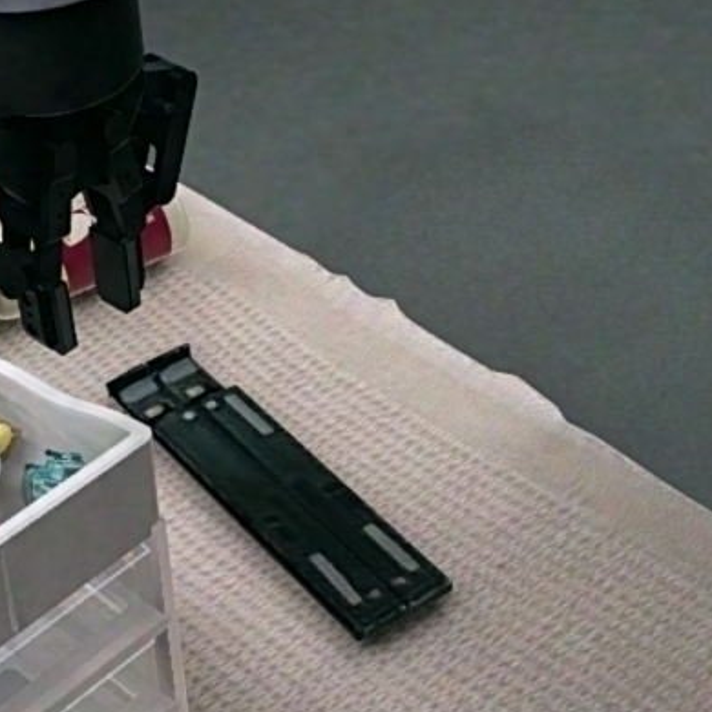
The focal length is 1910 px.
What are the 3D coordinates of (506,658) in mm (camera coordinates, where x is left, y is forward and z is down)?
(-82, 1049, 165)

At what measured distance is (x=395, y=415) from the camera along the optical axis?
3.947 ft

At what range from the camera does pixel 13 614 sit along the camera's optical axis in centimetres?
80.5

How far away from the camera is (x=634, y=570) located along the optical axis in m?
1.098

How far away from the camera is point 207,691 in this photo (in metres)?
1.034

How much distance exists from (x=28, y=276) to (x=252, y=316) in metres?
0.522

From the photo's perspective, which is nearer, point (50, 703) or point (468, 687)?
point (50, 703)

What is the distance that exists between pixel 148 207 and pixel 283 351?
45.5 cm

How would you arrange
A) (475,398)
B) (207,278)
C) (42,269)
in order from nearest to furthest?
(42,269) < (475,398) < (207,278)

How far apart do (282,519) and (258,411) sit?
9.7cm

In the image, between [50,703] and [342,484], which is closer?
[50,703]

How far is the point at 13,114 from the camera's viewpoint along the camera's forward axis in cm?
70.7

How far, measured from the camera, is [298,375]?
123.5 centimetres

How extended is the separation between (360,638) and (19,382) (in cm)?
27.3

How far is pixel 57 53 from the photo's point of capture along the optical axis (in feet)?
2.267

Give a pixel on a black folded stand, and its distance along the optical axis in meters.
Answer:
(384, 585), 1.075 meters

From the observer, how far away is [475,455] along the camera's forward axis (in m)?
1.173

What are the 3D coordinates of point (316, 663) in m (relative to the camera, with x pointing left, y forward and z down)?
(0.022, 1.048, 0.169)
